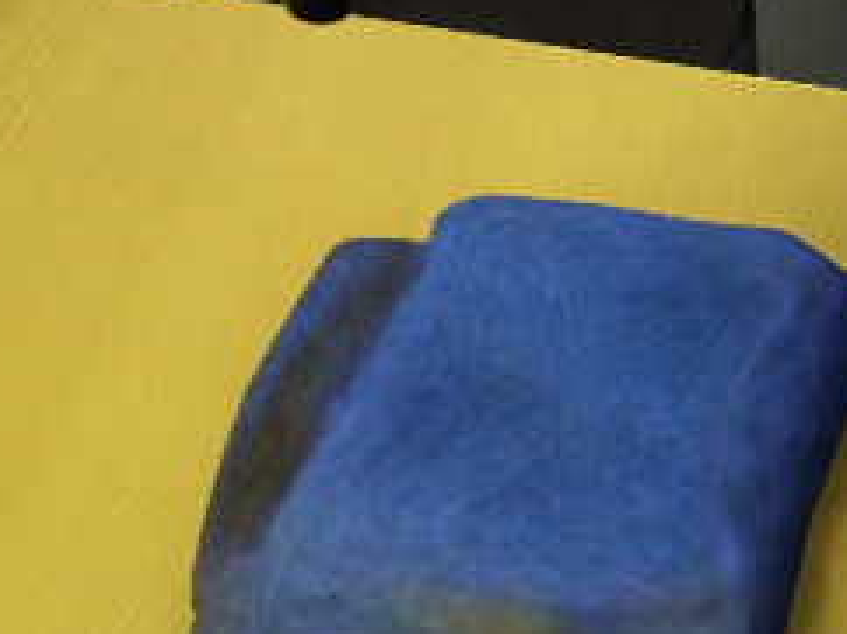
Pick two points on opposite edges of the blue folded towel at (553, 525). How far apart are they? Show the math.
True size ≈ 18.8 cm
Endpoints: (231, 429), (793, 597)
Apparent size = √((793 − 231)² + (597 − 429)²) = 587 px
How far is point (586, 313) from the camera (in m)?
0.769
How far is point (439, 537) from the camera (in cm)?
71.5
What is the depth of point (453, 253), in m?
0.786
